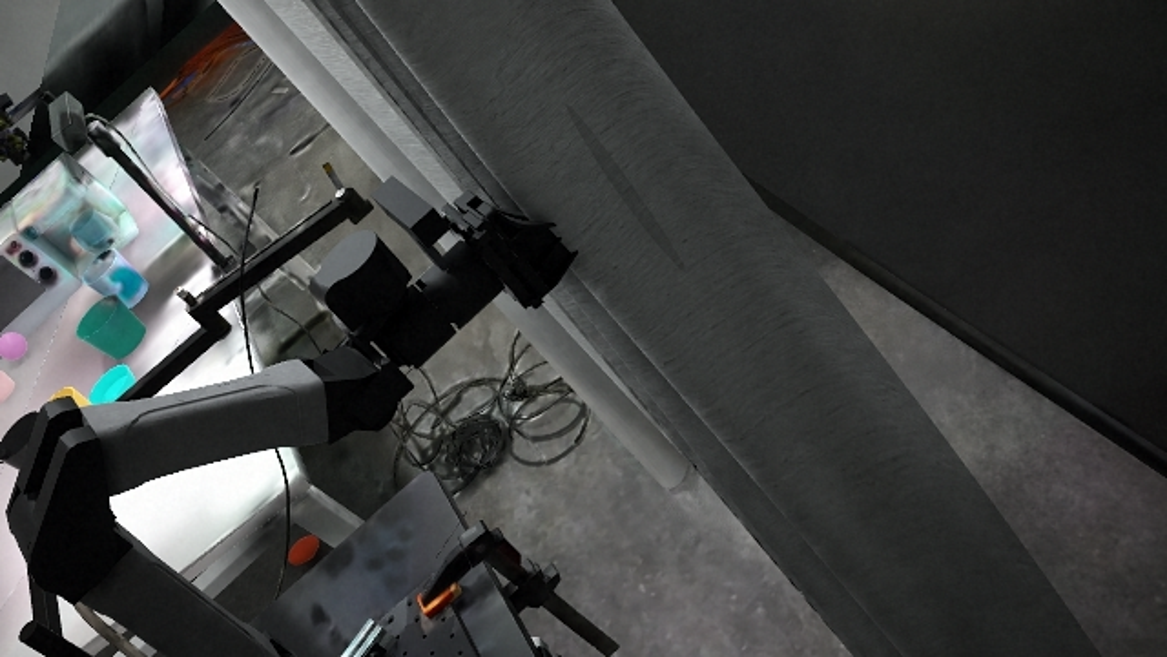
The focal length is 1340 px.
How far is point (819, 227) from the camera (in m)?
3.021
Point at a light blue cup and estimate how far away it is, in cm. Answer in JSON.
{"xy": [112, 265], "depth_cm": 289.9}
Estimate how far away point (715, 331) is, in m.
1.277
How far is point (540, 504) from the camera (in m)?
2.965
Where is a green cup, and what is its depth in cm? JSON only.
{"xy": [121, 325], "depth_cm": 278.8}
